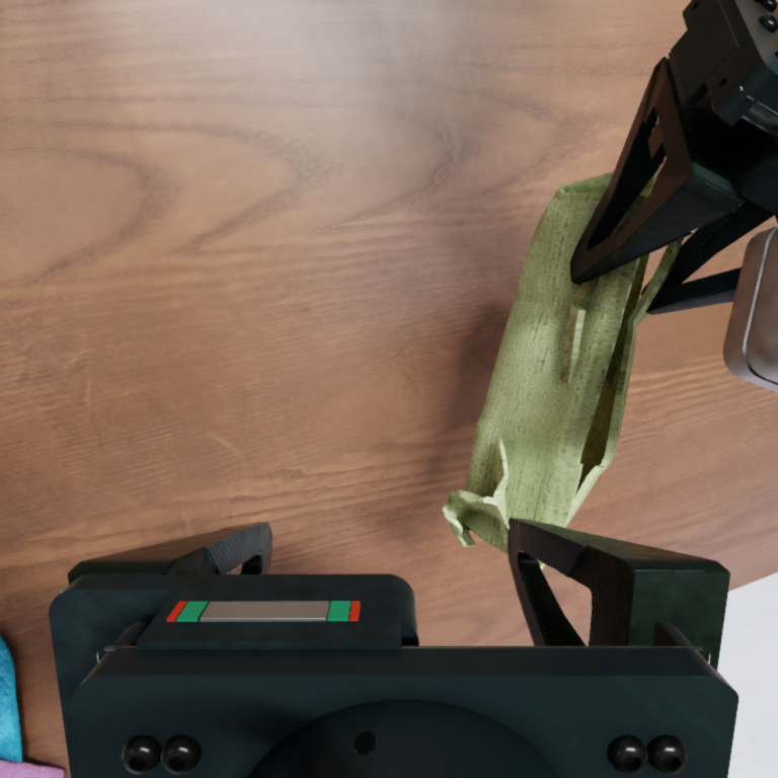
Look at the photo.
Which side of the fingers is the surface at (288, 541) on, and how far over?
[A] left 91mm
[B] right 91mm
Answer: [A] left 91mm
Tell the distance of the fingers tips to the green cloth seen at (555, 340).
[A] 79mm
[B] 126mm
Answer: [B] 126mm
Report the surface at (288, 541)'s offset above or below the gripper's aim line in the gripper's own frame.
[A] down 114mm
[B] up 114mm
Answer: [A] down 114mm
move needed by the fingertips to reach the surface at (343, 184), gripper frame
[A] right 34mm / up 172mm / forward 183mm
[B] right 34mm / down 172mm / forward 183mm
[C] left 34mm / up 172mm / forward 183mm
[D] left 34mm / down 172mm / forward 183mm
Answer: [C] left 34mm / up 172mm / forward 183mm
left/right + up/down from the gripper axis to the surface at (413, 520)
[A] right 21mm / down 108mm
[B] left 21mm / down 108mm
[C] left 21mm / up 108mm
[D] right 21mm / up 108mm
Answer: [A] right 21mm / down 108mm
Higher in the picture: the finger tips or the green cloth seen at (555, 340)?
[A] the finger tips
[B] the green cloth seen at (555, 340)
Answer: [B] the green cloth seen at (555, 340)
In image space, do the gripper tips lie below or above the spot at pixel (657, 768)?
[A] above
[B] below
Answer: [A] above
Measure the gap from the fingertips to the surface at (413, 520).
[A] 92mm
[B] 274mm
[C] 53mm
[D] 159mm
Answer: [B] 274mm
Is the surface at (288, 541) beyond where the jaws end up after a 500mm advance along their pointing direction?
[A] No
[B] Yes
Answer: [A] No
